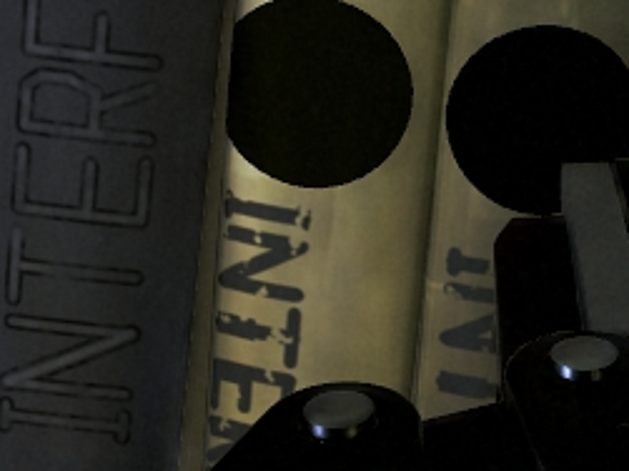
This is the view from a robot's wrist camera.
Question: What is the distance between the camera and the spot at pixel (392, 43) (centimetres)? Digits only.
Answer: 21.3

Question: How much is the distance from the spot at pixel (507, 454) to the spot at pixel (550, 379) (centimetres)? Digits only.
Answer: 0.7

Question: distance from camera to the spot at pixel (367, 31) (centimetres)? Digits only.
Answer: 21.2

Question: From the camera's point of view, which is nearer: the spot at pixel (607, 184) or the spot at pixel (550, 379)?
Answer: spot at pixel (550, 379)

